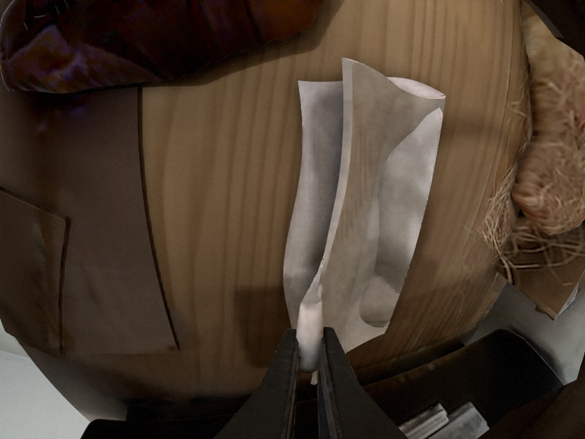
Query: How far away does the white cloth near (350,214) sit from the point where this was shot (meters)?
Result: 0.091
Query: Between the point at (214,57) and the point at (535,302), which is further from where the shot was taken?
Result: point at (535,302)
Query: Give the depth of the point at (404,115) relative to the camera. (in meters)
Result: 0.087
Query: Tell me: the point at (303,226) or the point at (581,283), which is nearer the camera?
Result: point at (303,226)
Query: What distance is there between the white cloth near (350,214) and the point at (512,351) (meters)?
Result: 0.250
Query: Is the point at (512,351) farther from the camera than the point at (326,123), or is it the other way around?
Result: point at (512,351)
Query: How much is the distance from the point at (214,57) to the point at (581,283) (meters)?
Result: 0.329
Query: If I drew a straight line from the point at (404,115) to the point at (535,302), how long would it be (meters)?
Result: 0.184
